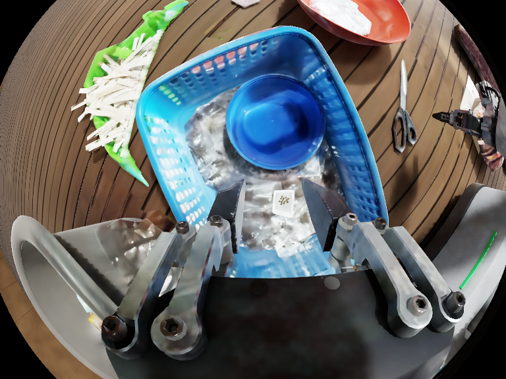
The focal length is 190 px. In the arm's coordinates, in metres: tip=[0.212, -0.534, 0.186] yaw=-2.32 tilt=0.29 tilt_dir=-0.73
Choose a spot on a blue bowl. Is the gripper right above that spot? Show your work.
Blue bowl: at (279, 108)
Spot straight below the gripper: (266, 168)
Gap right in the image ~ 0.027 m
Gap up in the image ~ 0.114 m
Image right, in the arm's axes = (cos(yaw), sin(yaw)) = (cos(-2.32), sin(-2.32)) = (-0.681, -0.732)
Image up, in the arm's axes = (-sin(yaw), cos(yaw)) = (0.732, -0.681)
Move = gap right * image right + gap up * image up = 0.027 * (-0.681, -0.732) + 0.114 * (0.732, -0.681) = (0.065, -0.097) m
New position = tip + move = (0.212, -0.534) + (0.065, -0.097) = (0.277, -0.631) m
Distance to move = sqrt(0.065**2 + (-0.097)**2) = 0.117 m
Lined up (within 0.02 m)? 0.117 >= 0.02, so no
